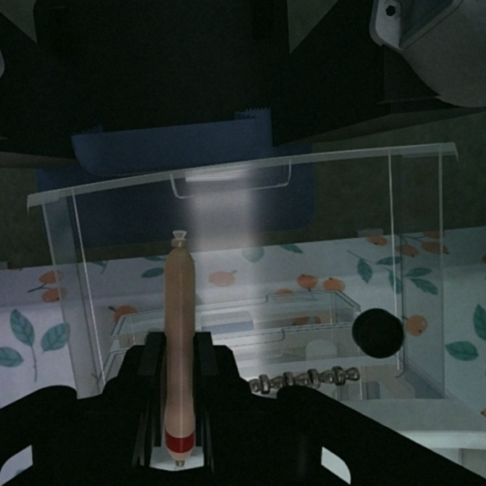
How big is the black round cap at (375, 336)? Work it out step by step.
Real span ≈ 2.8 cm
Edges: (364, 352), (392, 314)
Span in the image = √((392 − 364)² + (352 − 314)²) = 47 px
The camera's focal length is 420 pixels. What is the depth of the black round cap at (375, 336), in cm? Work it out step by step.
Depth = focal length × real span / span in the image = 420 × 2.8 / 47 = 25.0 cm
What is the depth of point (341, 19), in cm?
47.3
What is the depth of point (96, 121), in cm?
86.0
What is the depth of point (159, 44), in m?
0.994
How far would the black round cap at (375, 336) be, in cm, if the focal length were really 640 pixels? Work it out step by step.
Depth = focal length × real span / span in the image = 640 × 2.8 / 47 = 38.1 cm
